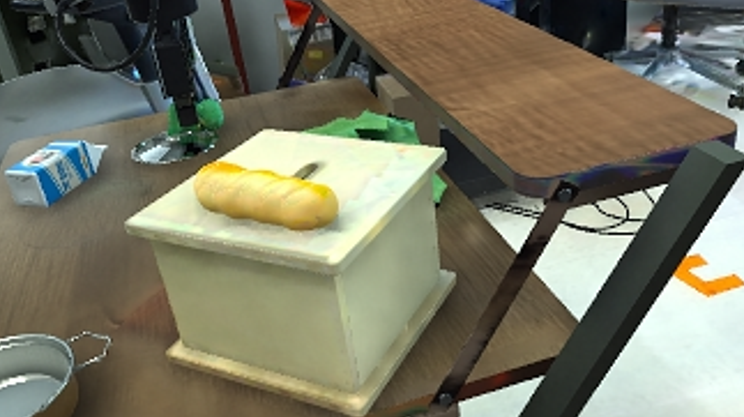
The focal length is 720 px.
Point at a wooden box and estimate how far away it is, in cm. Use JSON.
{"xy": [321, 307], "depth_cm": 40.7}
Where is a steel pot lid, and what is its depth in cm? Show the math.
Location: (185, 143)
Endpoints: (133, 149), (216, 144)
Size in pixels = √((216 − 133)² + (149 − 144)²) = 83 px
True size ≈ 9.8 cm
Distance = focal length × true size ÷ size in pixels = 720 × 9.8 ÷ 83 = 85.0 cm
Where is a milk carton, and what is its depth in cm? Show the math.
Location: (35, 183)
Endpoints: (13, 196), (100, 145)
Size in pixels = √((100 − 13)² + (196 − 145)²) = 101 px
True size ≈ 10.1 cm
Distance = focal length × true size ÷ size in pixels = 720 × 10.1 ÷ 101 = 72.0 cm
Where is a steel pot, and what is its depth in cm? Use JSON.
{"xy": [21, 388], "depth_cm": 47.8}
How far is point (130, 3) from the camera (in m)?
0.768
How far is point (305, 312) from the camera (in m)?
0.415
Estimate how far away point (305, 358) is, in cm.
43.5
